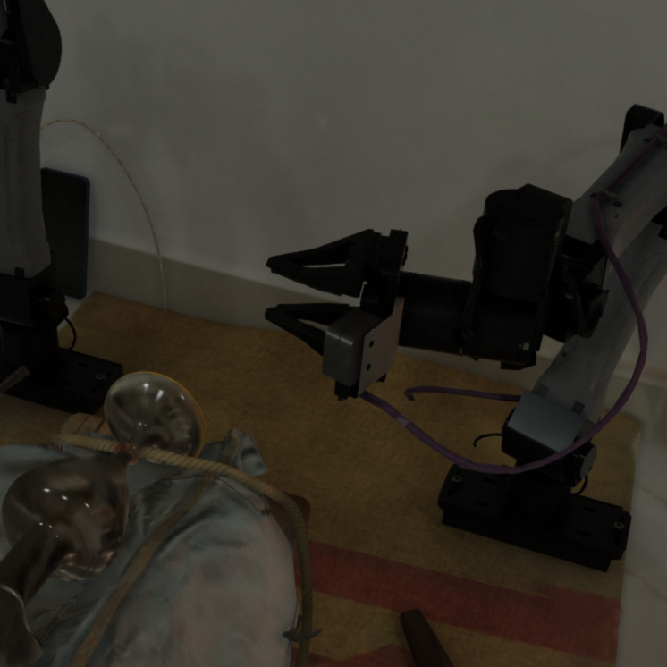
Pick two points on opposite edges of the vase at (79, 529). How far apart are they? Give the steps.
Actual span ≈ 8.4 cm
Opposite edges: (19, 476), (114, 561)
Span in pixels = √((114 - 19)² + (561 - 476)²) = 127 px
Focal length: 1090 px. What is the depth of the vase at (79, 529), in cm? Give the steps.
Depth = focal length · actual span / span in pixels = 1090 · 8.4 / 127 = 72.1 cm
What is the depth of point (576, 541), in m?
1.114
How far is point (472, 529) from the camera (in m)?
1.155
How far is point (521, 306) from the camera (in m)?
0.802
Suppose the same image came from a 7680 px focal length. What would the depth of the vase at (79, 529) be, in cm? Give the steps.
Depth = focal length · actual span / span in pixels = 7680 · 8.4 / 127 = 508.0 cm
